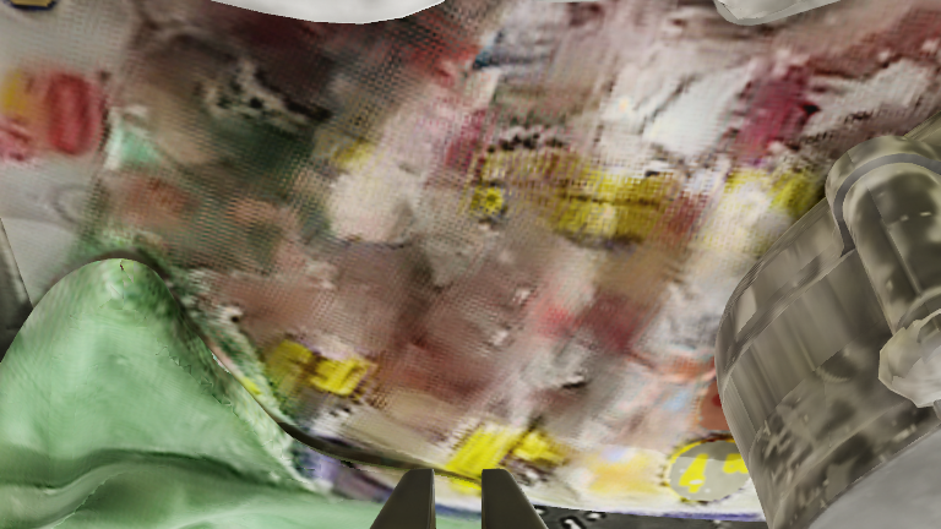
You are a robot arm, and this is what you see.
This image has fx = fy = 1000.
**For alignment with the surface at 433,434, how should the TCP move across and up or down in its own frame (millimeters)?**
left by 5 mm, then down by 66 mm

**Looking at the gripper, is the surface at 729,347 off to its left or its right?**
right

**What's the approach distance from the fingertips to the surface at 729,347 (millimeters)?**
~76 mm

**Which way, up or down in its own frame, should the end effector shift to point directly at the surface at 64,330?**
down

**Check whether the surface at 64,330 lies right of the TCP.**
no

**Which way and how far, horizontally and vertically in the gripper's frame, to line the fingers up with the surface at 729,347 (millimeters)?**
right by 54 mm, then down by 28 mm

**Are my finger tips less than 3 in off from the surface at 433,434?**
no

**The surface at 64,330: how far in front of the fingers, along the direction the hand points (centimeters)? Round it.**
~8 cm

